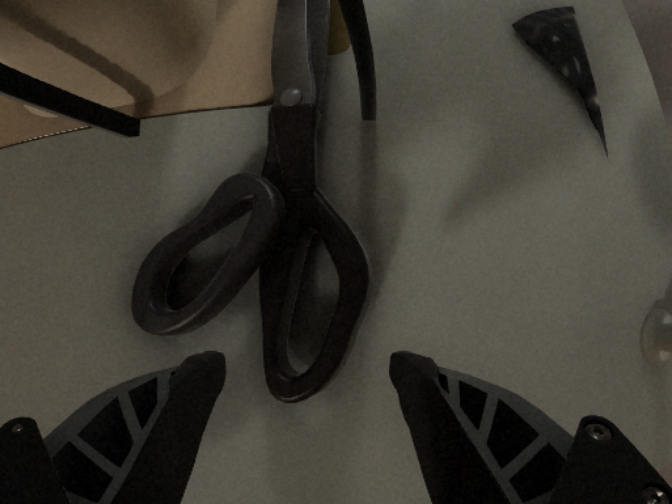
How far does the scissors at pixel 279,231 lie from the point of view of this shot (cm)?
Looks like 14.2cm.
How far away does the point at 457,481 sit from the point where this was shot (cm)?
Depth: 6.7cm.
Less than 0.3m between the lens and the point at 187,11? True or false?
True
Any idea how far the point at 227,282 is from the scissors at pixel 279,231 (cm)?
Approximately 2.6cm.
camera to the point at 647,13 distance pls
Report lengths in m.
It's roughly 0.307m from the lens.
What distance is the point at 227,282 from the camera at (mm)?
Looks like 132mm.
